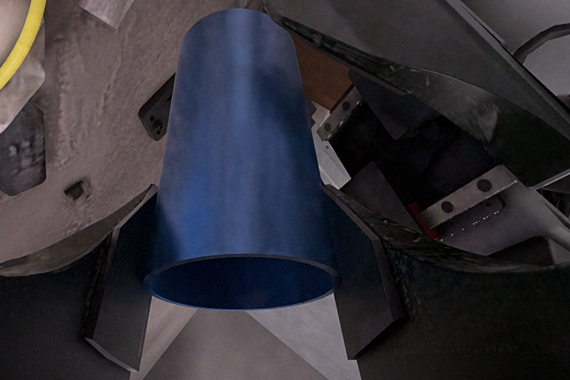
Prompt: Along the approach axis, how far is the grey tile near (111, 1) ahead of the jaws in cm? Roughly is fine.
Response: 19 cm.

Prompt: For the next grasp on the grey tile near (111, 1), shift left or shift right?
Response: Left.

